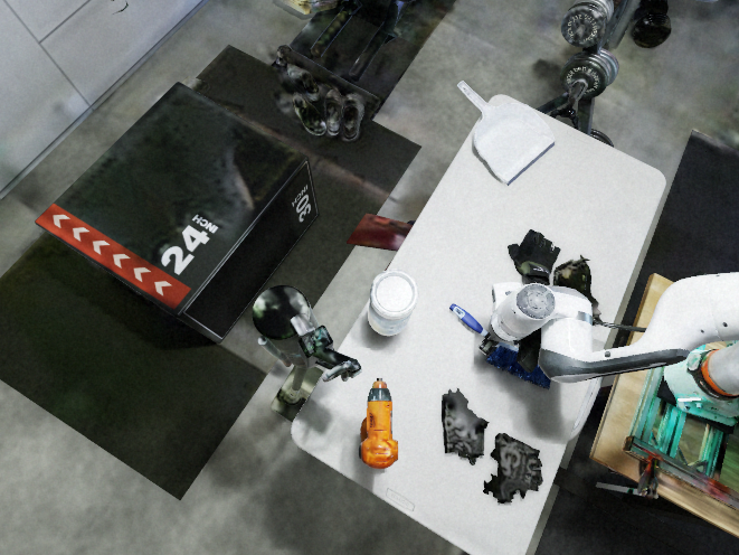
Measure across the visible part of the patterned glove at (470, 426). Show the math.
Actual span ≈ 10.8 cm
Opposite edges: (442, 426), (487, 426)
Apparent span = 487 - 442 = 45 px
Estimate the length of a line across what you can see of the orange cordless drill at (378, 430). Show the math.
Actual span ≈ 16.5 cm
Opposite edges: (378, 378), (378, 468)
Apparent span = 468 - 378 = 90 px
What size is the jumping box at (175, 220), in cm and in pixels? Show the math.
Actual span ≈ 75.2 cm
Opposite edges: (131, 287), (243, 118)
Apparent span = √((243 - 131)² + (287 - 118)²) = 203 px
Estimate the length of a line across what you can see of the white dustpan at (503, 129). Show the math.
Actual span ≈ 33.5 cm
Opposite edges: (461, 81), (533, 163)
Apparent span = √((533 - 461)² + (163 - 81)²) = 109 px
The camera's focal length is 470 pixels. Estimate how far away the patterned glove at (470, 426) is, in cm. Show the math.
Distance from the camera = focal length × actual span / apparent span = 470 × 10.8 / 45 = 112.8 cm
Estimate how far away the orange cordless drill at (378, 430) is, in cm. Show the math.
Distance from the camera = focal length × actual span / apparent span = 470 × 16.5 / 90 = 86.2 cm
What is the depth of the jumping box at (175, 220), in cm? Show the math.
Distance from the camera = focal length × actual span / apparent span = 470 × 75.2 / 203 = 174.1 cm
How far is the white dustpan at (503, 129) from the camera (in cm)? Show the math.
Distance from the camera = focal length × actual span / apparent span = 470 × 33.5 / 109 = 144.4 cm
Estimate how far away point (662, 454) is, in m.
1.242
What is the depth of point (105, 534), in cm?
173.1
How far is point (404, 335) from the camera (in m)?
1.208
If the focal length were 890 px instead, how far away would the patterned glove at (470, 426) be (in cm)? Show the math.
Distance from the camera = focal length × actual span / apparent span = 890 × 10.8 / 45 = 213.6 cm
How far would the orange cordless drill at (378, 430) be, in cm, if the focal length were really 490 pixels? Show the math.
Distance from the camera = focal length × actual span / apparent span = 490 × 16.5 / 90 = 89.8 cm
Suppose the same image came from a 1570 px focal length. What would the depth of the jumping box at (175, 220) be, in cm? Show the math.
Distance from the camera = focal length × actual span / apparent span = 1570 × 75.2 / 203 = 581.6 cm
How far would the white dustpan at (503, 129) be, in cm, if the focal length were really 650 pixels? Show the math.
Distance from the camera = focal length × actual span / apparent span = 650 × 33.5 / 109 = 199.8 cm
